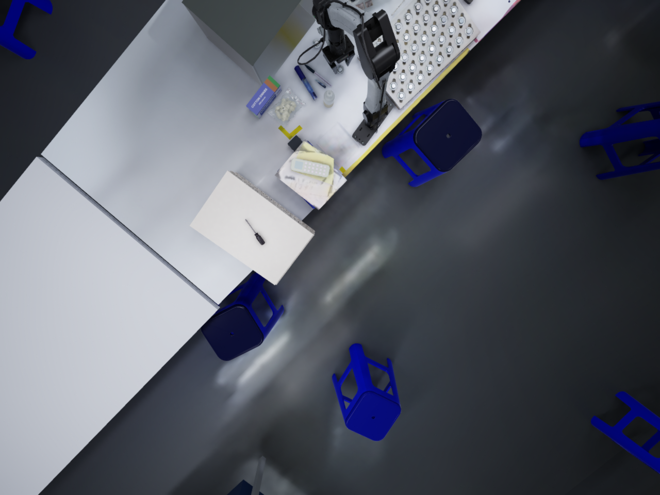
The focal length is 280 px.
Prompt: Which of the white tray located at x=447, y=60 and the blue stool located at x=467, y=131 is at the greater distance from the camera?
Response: The blue stool is further away.

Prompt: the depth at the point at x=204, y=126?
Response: Maybe 114cm.

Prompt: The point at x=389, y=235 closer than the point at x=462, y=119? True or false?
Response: false

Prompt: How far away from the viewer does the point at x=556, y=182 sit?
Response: That's 198cm.

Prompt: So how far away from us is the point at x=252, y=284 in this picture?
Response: Roughly 183cm from the viewpoint.

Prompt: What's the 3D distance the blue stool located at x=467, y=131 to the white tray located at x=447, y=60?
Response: I get 45cm.

